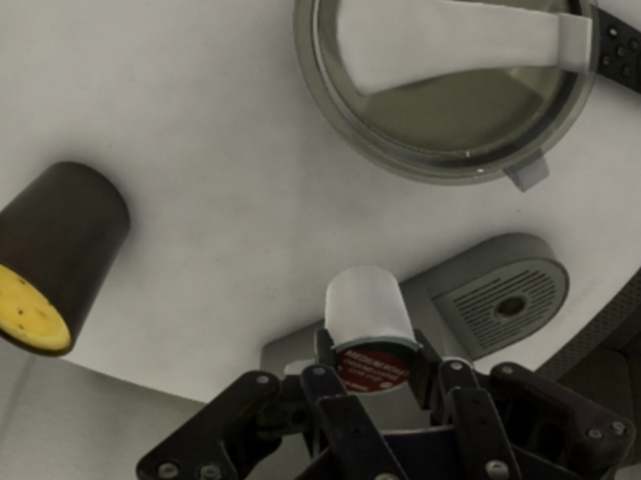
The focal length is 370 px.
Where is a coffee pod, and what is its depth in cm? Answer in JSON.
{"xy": [385, 363], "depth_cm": 14.6}
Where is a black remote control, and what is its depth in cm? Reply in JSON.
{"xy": [622, 51], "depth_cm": 13.7}
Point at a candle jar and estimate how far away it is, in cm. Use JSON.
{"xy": [69, 242], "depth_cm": 17.9}
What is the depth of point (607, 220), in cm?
23.0
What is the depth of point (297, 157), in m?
0.216
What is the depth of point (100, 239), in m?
0.205
